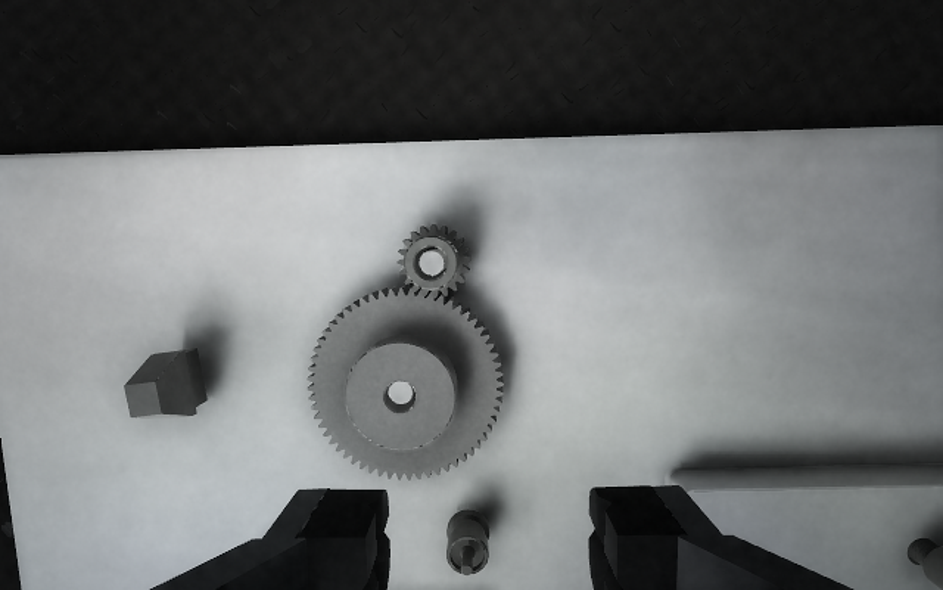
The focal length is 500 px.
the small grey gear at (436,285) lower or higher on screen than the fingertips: Higher.
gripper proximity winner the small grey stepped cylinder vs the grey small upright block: The small grey stepped cylinder.
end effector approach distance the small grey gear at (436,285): 6 cm.
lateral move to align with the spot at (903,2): Right: 13 cm.
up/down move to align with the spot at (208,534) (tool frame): Down: 5 cm.
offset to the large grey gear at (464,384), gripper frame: Left: 1 cm; up: 0 cm; forward: 7 cm.
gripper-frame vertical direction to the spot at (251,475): Down.
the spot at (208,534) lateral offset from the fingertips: Left: 10 cm.
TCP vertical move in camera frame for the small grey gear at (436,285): Up.
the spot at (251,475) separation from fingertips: 12 cm.
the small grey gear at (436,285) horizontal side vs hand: Left.
